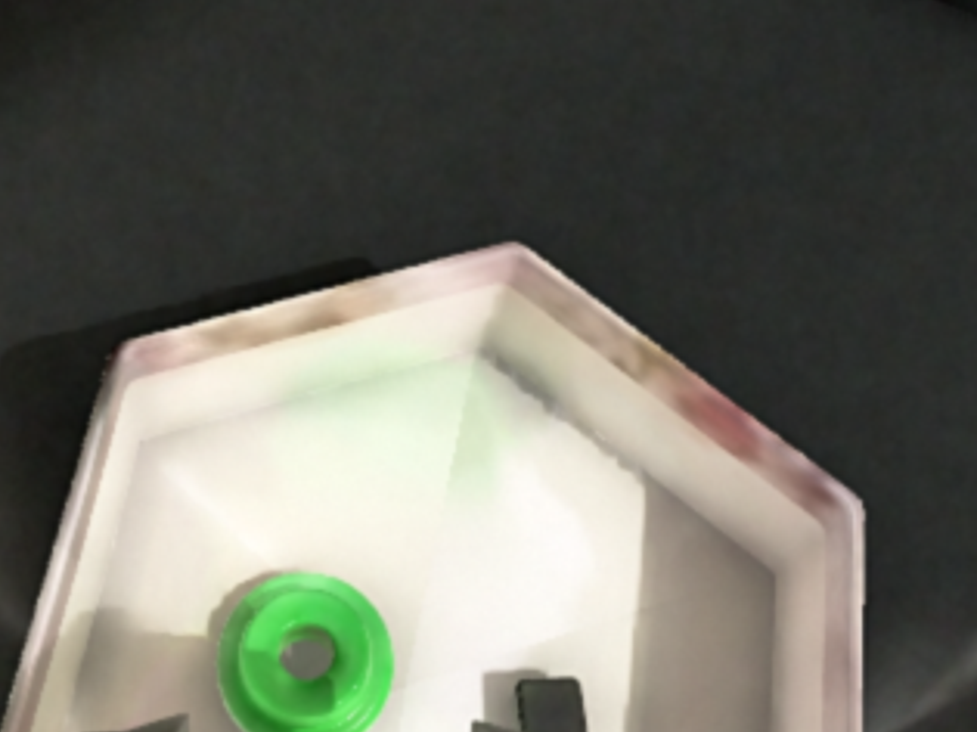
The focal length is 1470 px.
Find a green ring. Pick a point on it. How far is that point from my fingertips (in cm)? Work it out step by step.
Where the fingertips would meet: pixel (329, 728), depth ≈ 22.4 cm
Green ring: pixel (296, 721), depth ≈ 26.1 cm
Forward = object depth - fingertip depth = 26.1 - 22.4 = 3.7 cm
Right of the fingertips ≈ -0.5 cm
Down from the fingertips ≈ 1.2 cm
Straight-line distance = √(forward² + right² + down²) = √(3.7² + (-0.5)² + 1.2²) = 3.9 cm
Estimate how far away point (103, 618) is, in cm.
27.9
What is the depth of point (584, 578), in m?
0.285
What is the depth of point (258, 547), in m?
0.287
